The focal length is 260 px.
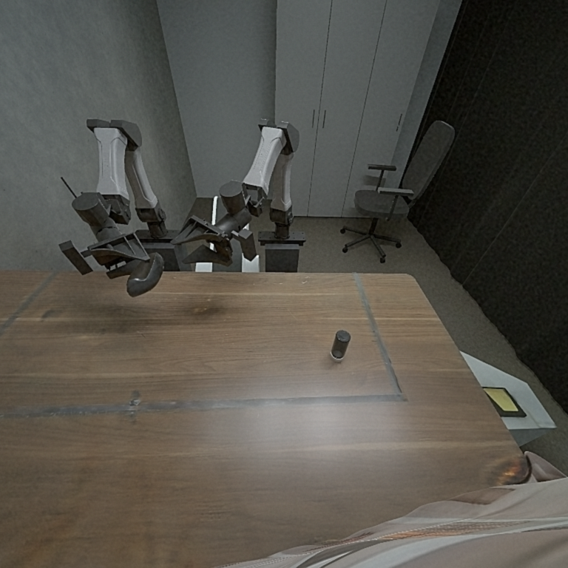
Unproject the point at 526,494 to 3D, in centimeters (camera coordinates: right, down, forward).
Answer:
(29.4, 25.5, 31.5)

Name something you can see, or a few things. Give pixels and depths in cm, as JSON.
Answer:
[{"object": "transparent bottle", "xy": [340, 335], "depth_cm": 63.5}, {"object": "black computer mouse", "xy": [152, 274], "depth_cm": 60.5}]

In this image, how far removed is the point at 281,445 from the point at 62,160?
59.63 inches

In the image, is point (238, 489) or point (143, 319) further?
point (143, 319)

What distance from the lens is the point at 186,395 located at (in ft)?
1.958

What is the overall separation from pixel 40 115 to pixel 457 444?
1.815 m

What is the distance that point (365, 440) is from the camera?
21.40 inches

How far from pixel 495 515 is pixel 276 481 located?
1.107ft

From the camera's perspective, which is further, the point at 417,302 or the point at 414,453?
the point at 417,302

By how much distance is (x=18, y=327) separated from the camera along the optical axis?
71.5cm

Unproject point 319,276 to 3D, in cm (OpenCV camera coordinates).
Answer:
(12.9, -2.8, 93.5)

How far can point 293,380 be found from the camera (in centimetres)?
63.5

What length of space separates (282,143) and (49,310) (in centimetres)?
84.3

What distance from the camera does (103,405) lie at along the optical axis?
57.2 centimetres

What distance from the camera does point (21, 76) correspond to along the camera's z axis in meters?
1.003

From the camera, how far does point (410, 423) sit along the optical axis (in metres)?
0.573

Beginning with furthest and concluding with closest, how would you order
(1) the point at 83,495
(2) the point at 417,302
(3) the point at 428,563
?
(2) the point at 417,302 → (1) the point at 83,495 → (3) the point at 428,563

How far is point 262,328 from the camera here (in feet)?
2.462
